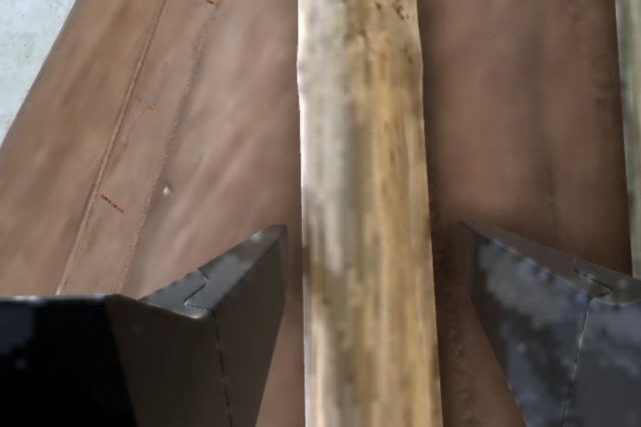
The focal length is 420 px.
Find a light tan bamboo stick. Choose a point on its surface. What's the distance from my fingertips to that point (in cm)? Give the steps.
Where the fingertips would meet: at (372, 241), depth: about 11.4 cm
Light tan bamboo stick: at (345, 20), depth: about 10.2 cm
Forward = object depth - fingertip depth = 10.2 - 11.4 = -1.2 cm
Right of the fingertips: about -0.7 cm
Down from the fingertips: about -5.5 cm
Straight-line distance = sqrt(forward^2 + right^2 + down^2) = sqrt((-1.2)^2 + (-0.7)^2 + (-5.5)^2) = 5.7 cm
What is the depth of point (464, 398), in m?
0.114
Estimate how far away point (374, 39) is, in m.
0.101
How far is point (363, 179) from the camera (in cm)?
9.6
